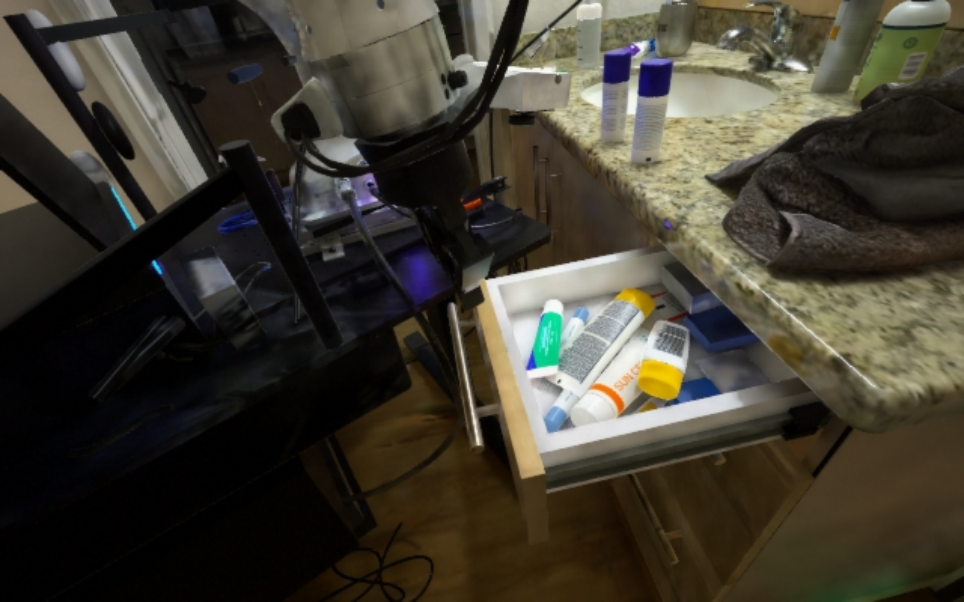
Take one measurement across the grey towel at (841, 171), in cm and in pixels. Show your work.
True size ≈ 13.6 cm
Edges: (832, 116), (858, 270)
Apparent size = √((858 − 832)² + (270 − 116)²) = 156 px
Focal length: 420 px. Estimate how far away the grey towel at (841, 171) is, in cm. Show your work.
Distance from the camera = focal length × true size ÷ apparent size = 420 × 13.6 ÷ 156 = 36.6 cm
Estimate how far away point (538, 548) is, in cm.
96.6
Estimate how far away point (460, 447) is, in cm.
119.4
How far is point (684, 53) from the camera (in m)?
1.017
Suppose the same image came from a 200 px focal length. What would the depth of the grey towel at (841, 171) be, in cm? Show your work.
Distance from the camera = focal length × true size ÷ apparent size = 200 × 13.6 ÷ 156 = 17.4 cm
